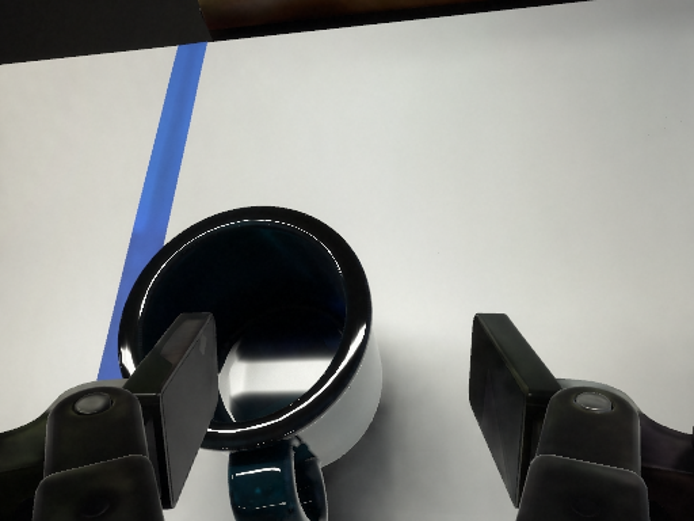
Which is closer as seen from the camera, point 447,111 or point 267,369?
point 267,369

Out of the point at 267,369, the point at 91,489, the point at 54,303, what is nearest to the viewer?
the point at 91,489

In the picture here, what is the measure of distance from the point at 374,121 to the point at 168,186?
14.3cm

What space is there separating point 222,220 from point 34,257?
19.3cm

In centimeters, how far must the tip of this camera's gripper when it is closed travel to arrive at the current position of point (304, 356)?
17.8

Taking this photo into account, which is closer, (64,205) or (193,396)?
(193,396)

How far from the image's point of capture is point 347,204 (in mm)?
367

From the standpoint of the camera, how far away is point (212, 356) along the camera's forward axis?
0.13 meters

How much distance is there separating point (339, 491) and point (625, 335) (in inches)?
6.43

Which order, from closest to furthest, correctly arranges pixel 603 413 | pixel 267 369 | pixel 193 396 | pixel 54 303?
pixel 603 413 < pixel 193 396 < pixel 267 369 < pixel 54 303

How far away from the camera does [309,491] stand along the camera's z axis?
27.2 centimetres

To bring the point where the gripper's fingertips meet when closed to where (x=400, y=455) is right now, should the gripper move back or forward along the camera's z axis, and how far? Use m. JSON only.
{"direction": "forward", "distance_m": 0.157}

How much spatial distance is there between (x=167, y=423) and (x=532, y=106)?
0.34m

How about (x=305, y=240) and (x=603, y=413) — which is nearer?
(x=603, y=413)

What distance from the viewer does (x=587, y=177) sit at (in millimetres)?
350

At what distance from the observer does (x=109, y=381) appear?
10.3 centimetres

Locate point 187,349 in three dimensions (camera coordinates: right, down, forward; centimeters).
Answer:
(-2.9, 1.6, 10.9)

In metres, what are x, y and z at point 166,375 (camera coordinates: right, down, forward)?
(-0.030, 0.019, 0.099)

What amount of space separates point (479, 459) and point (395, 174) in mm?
175

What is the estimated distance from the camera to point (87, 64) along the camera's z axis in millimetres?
466

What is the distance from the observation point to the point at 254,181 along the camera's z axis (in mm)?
387

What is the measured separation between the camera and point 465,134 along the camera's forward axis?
1.241 ft

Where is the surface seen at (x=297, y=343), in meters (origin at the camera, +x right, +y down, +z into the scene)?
(-0.026, 0.044, 0.314)

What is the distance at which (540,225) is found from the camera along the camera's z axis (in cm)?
34.0

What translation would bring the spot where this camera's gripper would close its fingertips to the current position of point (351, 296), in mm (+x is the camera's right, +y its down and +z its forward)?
(3, -6, 98)

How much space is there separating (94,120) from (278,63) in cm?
14.1

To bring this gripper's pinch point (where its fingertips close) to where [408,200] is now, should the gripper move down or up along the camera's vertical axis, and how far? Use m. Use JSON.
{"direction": "up", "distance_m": 0.056}
